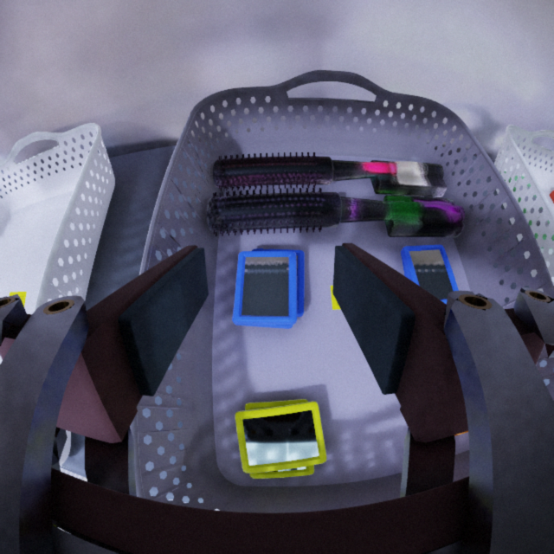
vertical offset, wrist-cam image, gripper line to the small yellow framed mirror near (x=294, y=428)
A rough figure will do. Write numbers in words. Four inches down.
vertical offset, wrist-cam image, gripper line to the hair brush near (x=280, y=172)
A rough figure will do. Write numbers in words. Two inches up.
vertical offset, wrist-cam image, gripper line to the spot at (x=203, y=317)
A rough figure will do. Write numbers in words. Two inches down.
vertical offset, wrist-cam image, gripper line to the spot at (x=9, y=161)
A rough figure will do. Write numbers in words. Four inches up.
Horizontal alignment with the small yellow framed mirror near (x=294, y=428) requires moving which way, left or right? Right.
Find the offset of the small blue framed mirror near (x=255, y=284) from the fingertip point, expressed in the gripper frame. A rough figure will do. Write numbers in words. Zero inches left / one inch down / three inches forward.
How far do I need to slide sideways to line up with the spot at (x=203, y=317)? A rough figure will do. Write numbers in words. Two inches left.
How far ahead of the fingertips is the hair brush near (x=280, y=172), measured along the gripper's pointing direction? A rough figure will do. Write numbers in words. Six inches.
